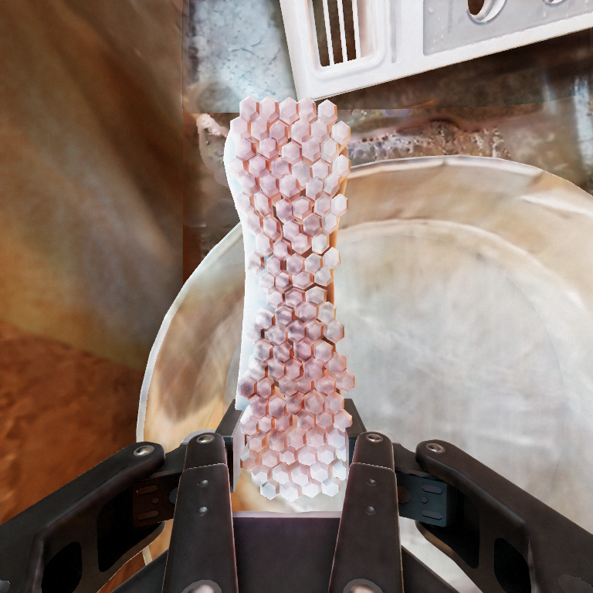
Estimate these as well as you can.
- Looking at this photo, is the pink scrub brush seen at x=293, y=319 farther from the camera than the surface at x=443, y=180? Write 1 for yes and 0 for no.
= 0
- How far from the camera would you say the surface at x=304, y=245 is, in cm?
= 11
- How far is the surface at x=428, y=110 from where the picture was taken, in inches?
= 12
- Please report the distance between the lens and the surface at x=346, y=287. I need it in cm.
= 27
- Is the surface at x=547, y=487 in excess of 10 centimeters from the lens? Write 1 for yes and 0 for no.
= 1
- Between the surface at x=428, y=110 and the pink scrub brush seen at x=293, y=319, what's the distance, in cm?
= 31
